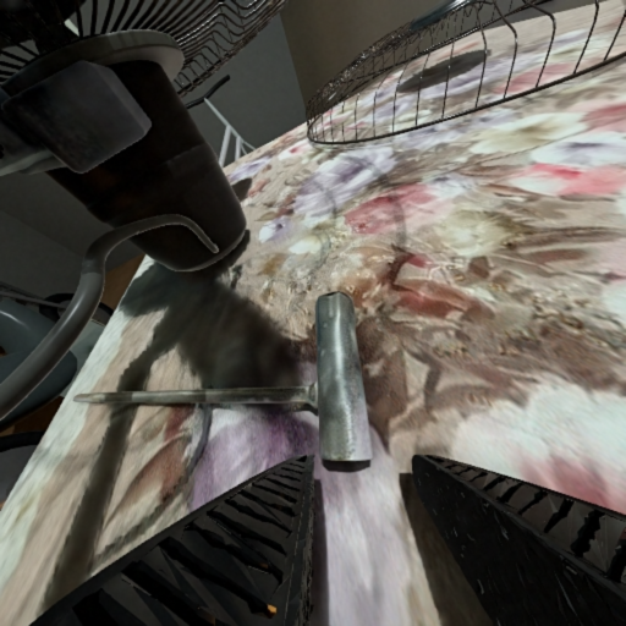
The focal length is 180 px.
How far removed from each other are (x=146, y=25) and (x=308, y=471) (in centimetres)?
25.6

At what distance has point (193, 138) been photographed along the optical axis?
0.154m

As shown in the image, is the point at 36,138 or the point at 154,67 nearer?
the point at 36,138

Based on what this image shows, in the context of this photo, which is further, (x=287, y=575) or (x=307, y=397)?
(x=307, y=397)

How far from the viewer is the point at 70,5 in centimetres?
14.7

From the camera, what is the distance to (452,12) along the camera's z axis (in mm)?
248

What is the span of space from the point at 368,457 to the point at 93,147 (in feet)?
0.613

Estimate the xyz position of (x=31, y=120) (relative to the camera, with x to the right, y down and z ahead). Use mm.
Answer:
(-118, -80, 77)

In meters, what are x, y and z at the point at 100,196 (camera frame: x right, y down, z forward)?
(-0.158, -0.087, 0.137)

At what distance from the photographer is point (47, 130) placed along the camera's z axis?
3.14 inches

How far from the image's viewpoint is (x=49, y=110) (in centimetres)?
7.8

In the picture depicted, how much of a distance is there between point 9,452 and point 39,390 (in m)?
0.277

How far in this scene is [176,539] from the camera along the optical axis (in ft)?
0.088

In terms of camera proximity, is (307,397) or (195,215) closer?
(307,397)

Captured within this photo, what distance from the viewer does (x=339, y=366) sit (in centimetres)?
8.5

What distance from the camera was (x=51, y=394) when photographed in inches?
41.26

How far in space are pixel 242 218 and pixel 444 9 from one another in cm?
40.9
